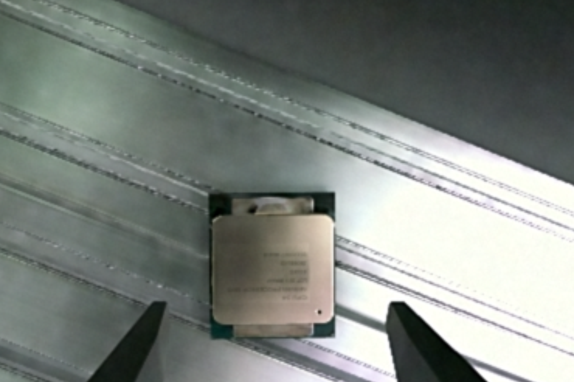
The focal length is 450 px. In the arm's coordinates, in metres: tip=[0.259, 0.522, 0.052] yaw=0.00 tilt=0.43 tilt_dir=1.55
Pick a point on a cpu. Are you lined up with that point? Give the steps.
Cpu: at (255, 298)
Going straight down, the gripper lands at: (271, 281)
Offset right in the picture ≈ -0.006 m
Offset up in the picture ≈ -0.006 m
Picture right, in the arm's axes = (cos(yaw), sin(yaw)) = (cos(0.00), sin(0.00)) = (1.000, 0.000)
Picture up, in the arm's axes = (-sin(yaw), cos(yaw)) = (0.000, 1.000)
Move = offset right * picture right + offset up * picture up = -0.006 * (1.000, 0.000) + (-0.006) * (0.000, 1.000) = (-0.006, -0.006) m
New position = tip + move = (0.259, 0.522) + (-0.006, -0.006) = (0.253, 0.516) m
Distance to move = sqrt((-0.006)^2 + (-0.006)^2) = 0.008 m
Lined up (within 0.02 m)? 0.008 < 0.02, so yes
